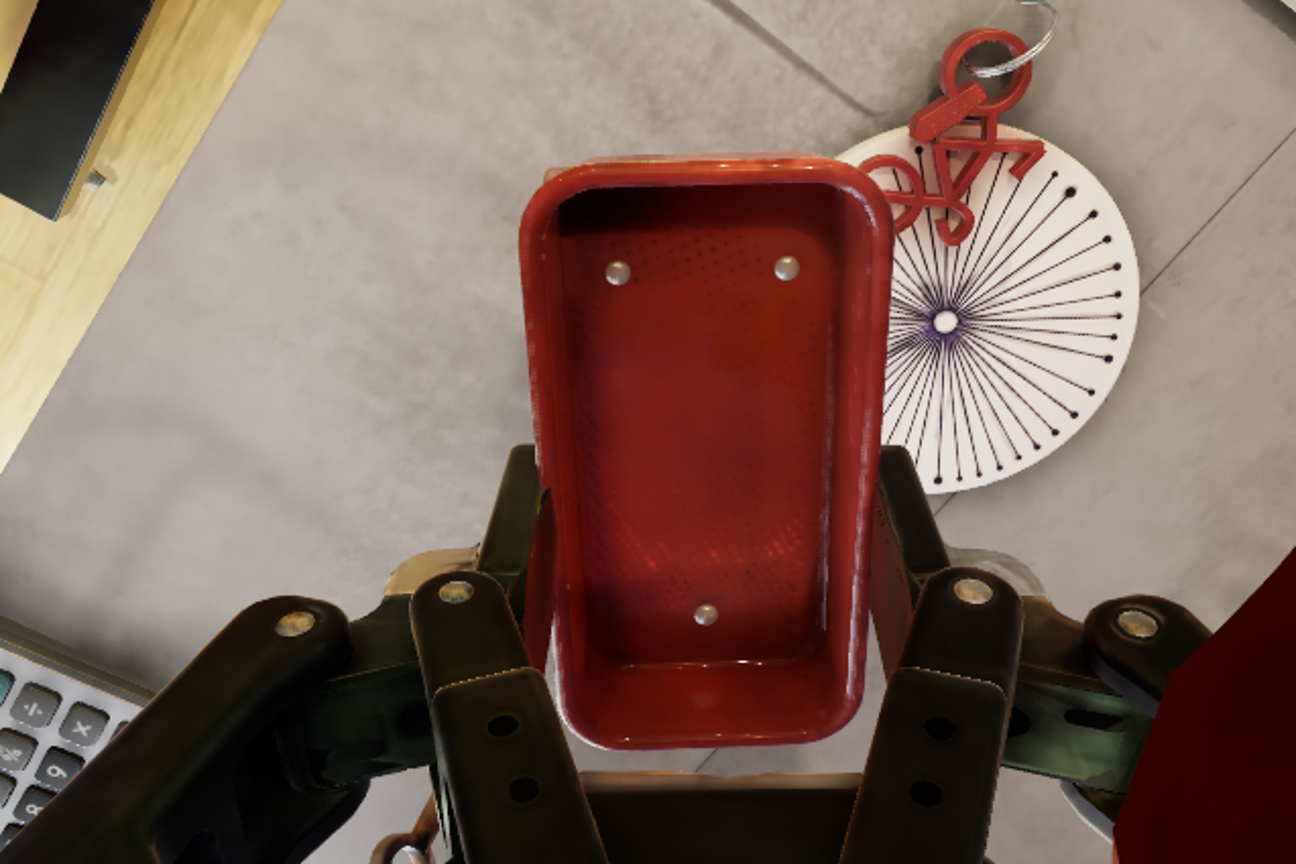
Tell me the distance between the camera and the red open container.
Answer: The depth of the red open container is 18cm.
Test: the red open container width greater than 3.2cm? Reply YES or NO.
Answer: YES.
